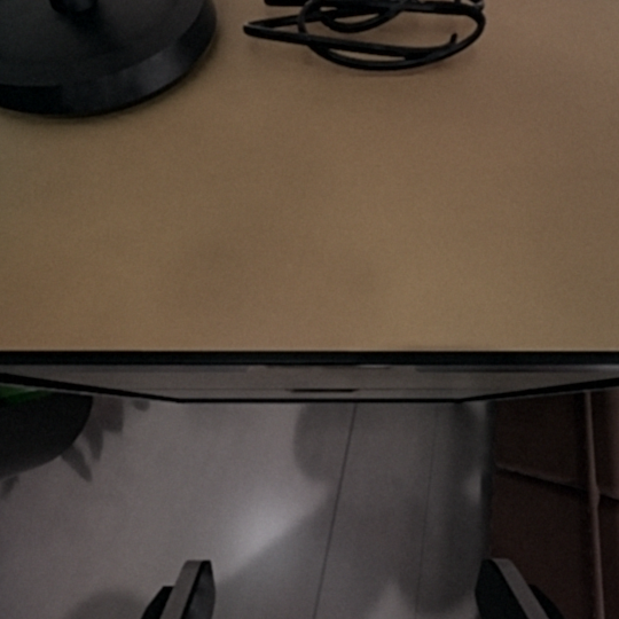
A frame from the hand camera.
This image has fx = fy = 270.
I'd like to know the distance between the spot at column 182, row 414 and the spot at column 581, row 232. Report lengths in mm.

532mm

what is distance of the spot at column 581, row 232 to the camera
Report lengths in mm.

133mm

depth from camera for the spot at column 534, row 538
Report lengths in mm.

277mm

Estimate the real-world distance between the spot at column 101, row 320 and the spot at column 534, row 538. Report lengths in mm.

466mm

So which is further, the spot at column 596, row 42 or the spot at column 588, row 275?

the spot at column 596, row 42

